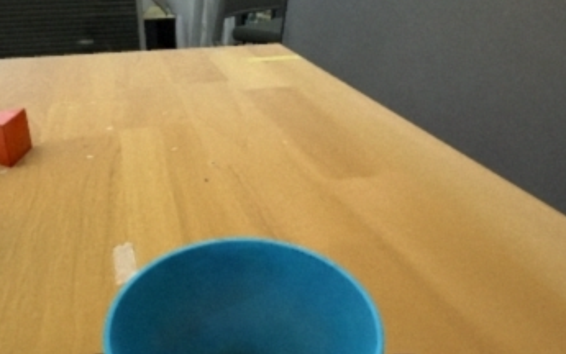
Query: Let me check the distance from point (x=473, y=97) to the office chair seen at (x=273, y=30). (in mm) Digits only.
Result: 1366
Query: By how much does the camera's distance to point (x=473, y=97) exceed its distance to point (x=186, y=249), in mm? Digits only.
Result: 564
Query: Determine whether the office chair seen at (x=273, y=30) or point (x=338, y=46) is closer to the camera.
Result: point (x=338, y=46)
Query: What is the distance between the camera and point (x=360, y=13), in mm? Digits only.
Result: 1019
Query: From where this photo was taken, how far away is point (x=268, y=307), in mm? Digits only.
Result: 179
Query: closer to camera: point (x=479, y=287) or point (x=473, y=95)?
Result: point (x=479, y=287)
